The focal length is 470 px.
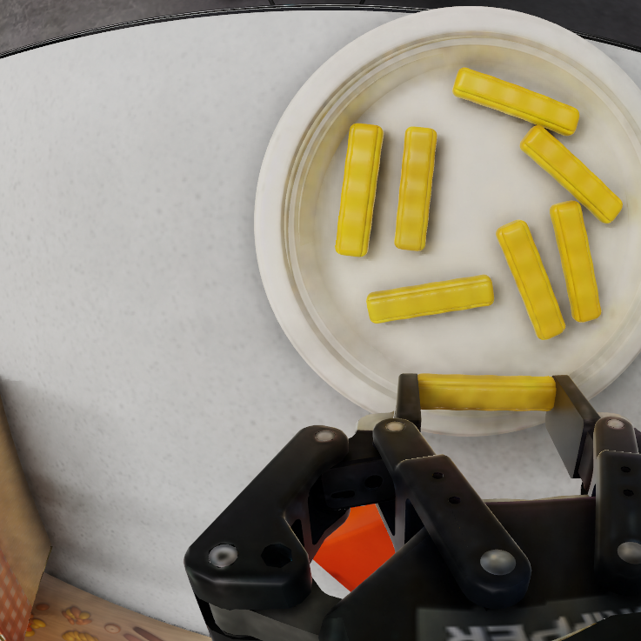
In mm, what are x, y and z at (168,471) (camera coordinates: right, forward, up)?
(-89, 253, -85)

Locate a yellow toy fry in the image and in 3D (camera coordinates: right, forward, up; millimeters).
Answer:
[383,305], at (26, 191, 6)

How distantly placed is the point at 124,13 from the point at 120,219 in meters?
1.15

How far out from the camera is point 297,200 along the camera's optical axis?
18.1 centimetres

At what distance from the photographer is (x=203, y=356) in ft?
0.74

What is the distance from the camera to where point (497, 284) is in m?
0.19

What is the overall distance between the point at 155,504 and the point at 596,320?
262 millimetres

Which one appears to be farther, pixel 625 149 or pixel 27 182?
pixel 27 182

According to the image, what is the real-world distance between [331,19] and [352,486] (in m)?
0.18

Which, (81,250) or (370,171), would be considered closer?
(370,171)

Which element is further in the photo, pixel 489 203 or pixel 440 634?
pixel 489 203

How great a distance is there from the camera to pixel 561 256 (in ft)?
0.58

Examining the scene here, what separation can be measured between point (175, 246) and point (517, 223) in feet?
0.49

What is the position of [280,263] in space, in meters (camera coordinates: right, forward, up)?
(-0.016, 0.184, 0.022)

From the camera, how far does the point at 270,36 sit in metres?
0.18

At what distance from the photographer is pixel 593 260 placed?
179mm

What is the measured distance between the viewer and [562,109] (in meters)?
0.15

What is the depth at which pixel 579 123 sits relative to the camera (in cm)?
16.3
